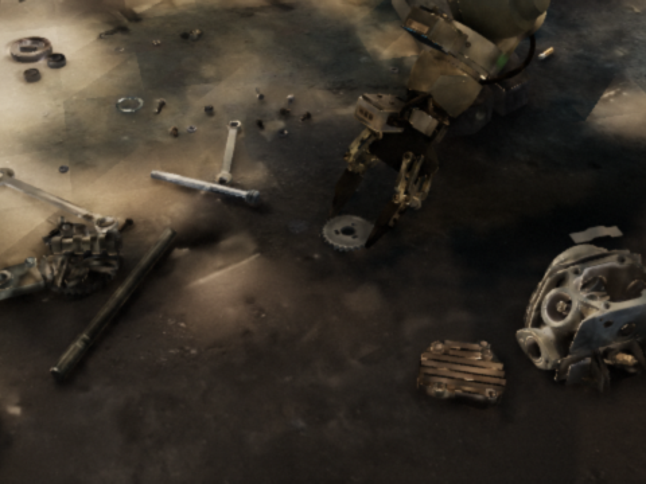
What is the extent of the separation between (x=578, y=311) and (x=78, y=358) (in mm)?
512

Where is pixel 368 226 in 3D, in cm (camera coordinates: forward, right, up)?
(103.9, 5.0, 1.7)

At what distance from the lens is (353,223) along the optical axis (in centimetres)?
104.5

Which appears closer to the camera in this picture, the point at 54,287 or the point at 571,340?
the point at 571,340

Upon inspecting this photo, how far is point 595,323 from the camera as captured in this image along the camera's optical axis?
35.82 inches

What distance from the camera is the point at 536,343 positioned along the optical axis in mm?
979

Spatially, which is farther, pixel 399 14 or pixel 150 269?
pixel 399 14

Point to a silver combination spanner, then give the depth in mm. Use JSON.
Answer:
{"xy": [225, 167], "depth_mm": 1228}

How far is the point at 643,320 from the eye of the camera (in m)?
0.930

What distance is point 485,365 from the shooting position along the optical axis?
947 millimetres

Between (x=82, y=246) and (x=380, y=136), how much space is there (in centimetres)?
36.9

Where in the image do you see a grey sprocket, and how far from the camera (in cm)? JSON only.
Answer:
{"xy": [362, 235], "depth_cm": 102.6}

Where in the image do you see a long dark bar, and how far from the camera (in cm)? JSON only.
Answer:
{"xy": [116, 303], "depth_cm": 101.9}

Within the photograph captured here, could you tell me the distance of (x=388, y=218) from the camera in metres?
0.995

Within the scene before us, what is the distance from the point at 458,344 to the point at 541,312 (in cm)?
9.1

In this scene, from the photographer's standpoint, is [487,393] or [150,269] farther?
[150,269]

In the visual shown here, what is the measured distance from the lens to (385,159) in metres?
1.011

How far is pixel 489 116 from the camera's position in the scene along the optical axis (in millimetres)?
1314

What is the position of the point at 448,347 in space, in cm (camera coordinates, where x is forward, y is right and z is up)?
(96.8, 13.1, -11.0)

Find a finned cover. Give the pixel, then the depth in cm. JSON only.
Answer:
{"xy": [475, 379], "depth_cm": 93.4}

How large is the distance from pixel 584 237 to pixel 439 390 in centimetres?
32.8
